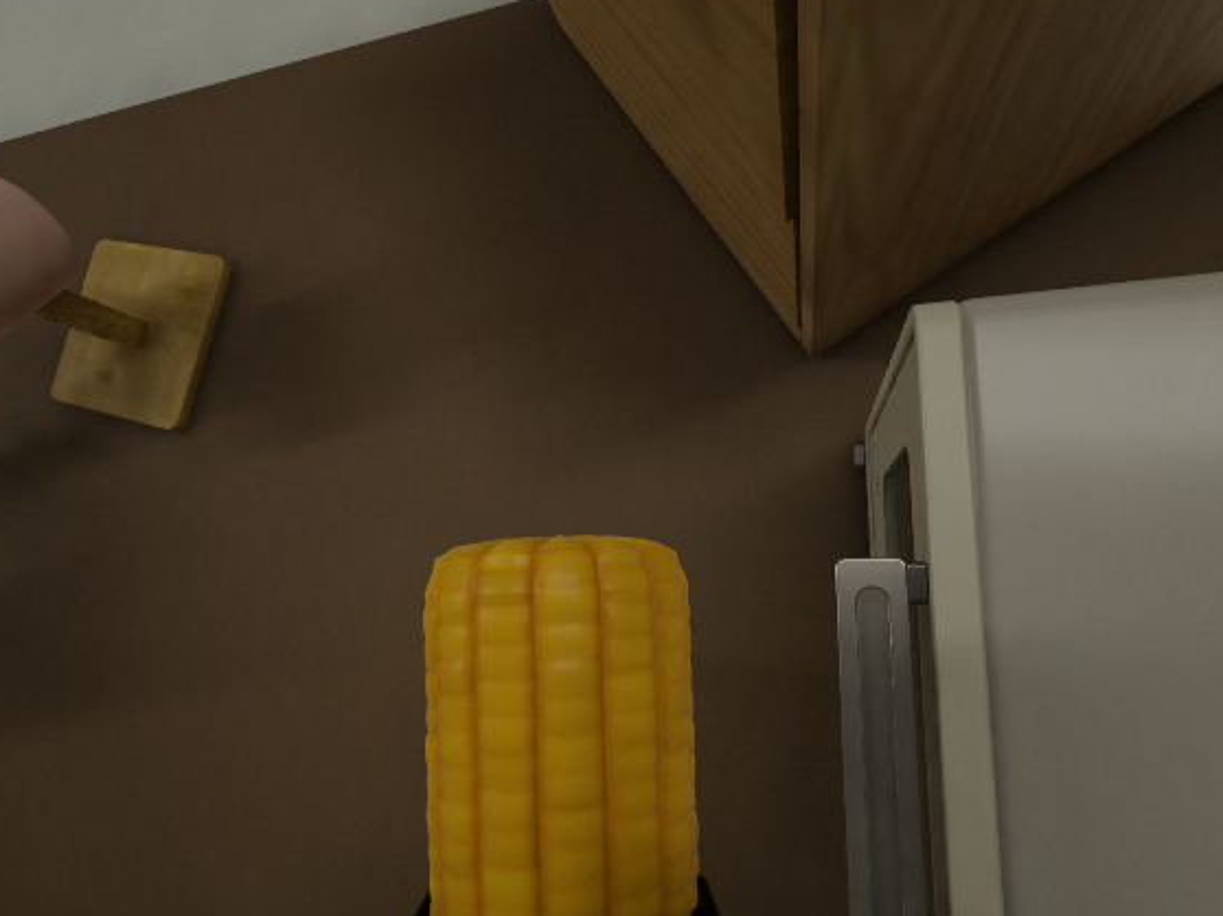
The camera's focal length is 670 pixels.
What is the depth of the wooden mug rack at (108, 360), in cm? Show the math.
True size ≈ 15.3 cm
Opposite edges: (100, 411), (145, 245)
Apparent size = √((145 - 100)² + (411 - 245)²) = 172 px
Distance from the camera = focal length × true size / apparent size = 670 × 15.3 / 172 = 59.6 cm
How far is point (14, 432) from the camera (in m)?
0.629
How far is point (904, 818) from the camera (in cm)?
20.8
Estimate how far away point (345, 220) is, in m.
0.547
